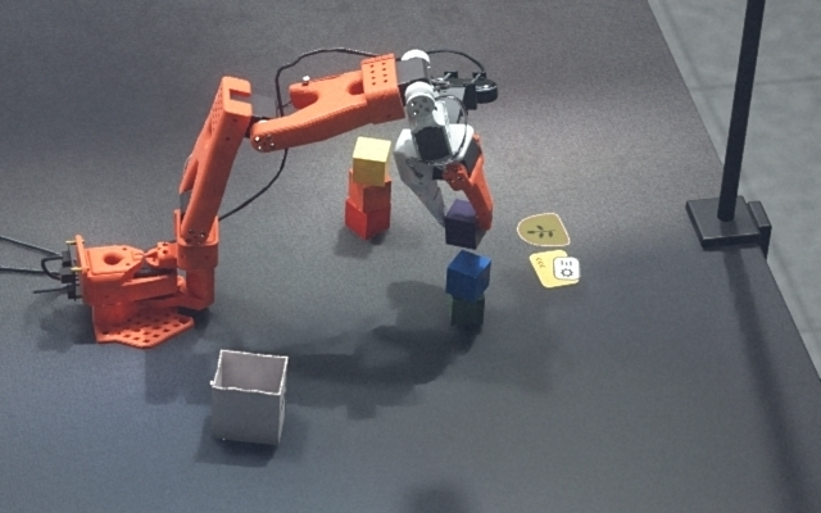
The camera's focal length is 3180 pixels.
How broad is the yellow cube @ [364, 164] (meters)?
0.04 metres
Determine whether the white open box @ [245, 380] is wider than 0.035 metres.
yes
